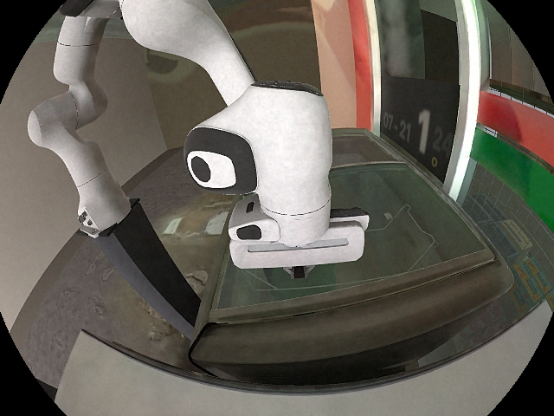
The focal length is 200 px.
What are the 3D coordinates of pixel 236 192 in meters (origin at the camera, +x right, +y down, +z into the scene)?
(-0.044, -0.017, 0.220)

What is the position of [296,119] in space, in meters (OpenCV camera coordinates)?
(0.016, -0.074, 0.158)

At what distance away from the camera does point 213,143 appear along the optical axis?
187 mm

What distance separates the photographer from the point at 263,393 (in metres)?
0.145

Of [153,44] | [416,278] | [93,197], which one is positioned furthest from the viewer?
[93,197]

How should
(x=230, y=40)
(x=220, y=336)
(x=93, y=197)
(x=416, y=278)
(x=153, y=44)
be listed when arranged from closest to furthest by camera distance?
(x=153, y=44) < (x=230, y=40) < (x=416, y=278) < (x=220, y=336) < (x=93, y=197)

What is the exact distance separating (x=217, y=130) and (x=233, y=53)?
147mm

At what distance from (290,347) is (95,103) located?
67.6cm

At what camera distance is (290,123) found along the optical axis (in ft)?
0.525

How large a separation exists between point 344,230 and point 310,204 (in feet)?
0.268

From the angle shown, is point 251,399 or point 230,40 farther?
point 230,40

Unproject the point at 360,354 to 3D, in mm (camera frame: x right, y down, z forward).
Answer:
(147, 259, 273)

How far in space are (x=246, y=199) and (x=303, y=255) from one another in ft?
0.372

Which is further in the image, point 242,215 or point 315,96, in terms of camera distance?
point 242,215

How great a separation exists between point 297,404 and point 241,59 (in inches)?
16.87

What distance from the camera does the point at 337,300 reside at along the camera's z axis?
294mm

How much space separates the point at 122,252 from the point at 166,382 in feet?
1.446

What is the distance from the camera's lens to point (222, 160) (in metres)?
0.190

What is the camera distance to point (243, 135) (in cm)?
18.3

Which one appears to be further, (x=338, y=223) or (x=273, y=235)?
(x=338, y=223)

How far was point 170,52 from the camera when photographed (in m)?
0.197

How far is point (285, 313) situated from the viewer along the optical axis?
307 millimetres

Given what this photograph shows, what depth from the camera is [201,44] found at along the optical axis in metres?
0.199
